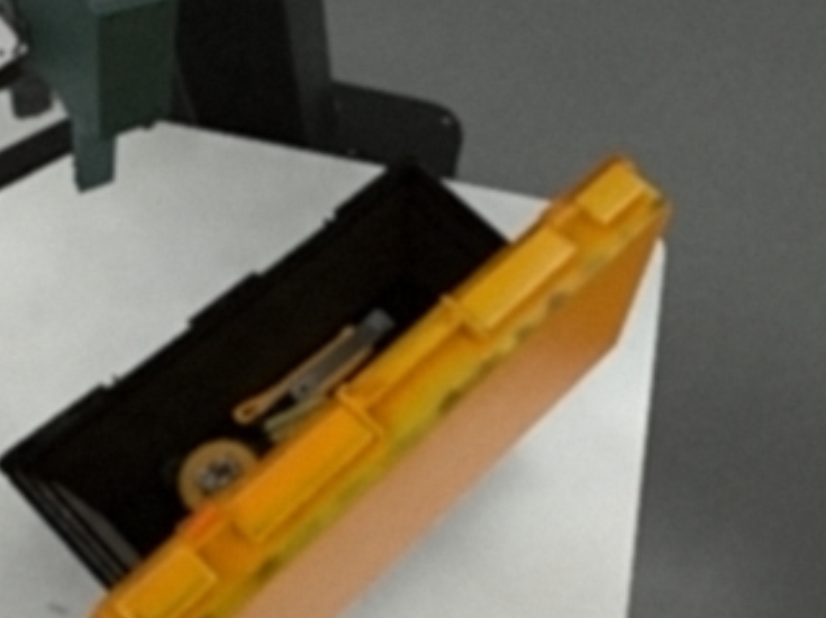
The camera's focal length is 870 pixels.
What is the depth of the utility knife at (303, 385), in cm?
72.6
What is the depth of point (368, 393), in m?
0.403
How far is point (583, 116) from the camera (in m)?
1.856
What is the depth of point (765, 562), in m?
1.514
